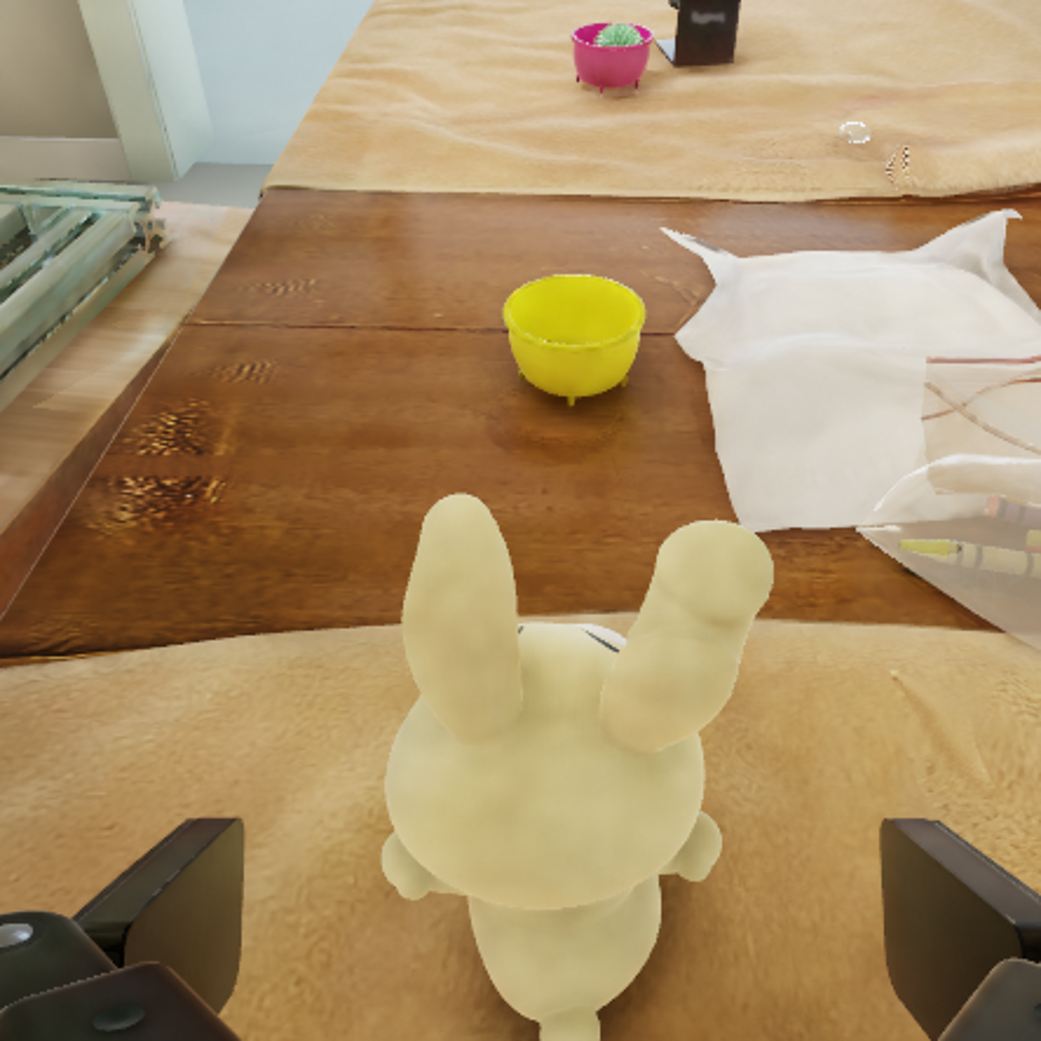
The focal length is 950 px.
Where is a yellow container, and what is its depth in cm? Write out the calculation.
Position in the image: (547, 327)
Opposite edges: (508, 339), (639, 339)
Apparent span = 639 − 508 = 131 px
True span ≈ 5.5 cm
Distance = focal length × true span / apparent span = 950 × 5.5 / 131 = 39.9 cm
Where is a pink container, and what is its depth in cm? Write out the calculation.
Position in the image: (634, 62)
Opposite edges: (572, 58), (648, 58)
Apparent span = 648 − 572 = 76 px
True span ≈ 5.4 cm
Distance = focal length × true span / apparent span = 950 × 5.4 / 76 = 67.5 cm
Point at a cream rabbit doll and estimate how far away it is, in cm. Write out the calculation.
Position in the image: (533, 732)
Opposite edges: (394, 744), (700, 804)
Apparent span = √((700 − 394)² + (804 − 744)²) = 312 px
True span ≈ 5.8 cm
Distance = focal length × true span / apparent span = 950 × 5.8 / 312 = 17.7 cm
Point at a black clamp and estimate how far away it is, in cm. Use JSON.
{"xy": [709, 15], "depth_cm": 70.3}
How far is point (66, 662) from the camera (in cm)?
30.3
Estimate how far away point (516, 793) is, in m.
0.17
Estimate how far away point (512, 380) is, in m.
0.42
